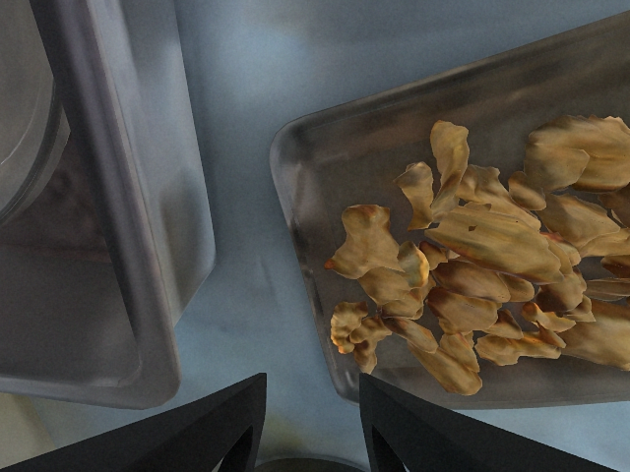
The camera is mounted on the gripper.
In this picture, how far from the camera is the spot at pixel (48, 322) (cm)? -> about 12 centimetres
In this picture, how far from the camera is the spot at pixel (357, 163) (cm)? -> about 14 centimetres
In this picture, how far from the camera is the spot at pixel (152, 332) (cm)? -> about 8 centimetres
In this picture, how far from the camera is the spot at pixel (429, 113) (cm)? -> about 11 centimetres
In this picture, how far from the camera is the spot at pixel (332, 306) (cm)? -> about 16 centimetres
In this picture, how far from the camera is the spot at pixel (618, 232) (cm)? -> about 12 centimetres
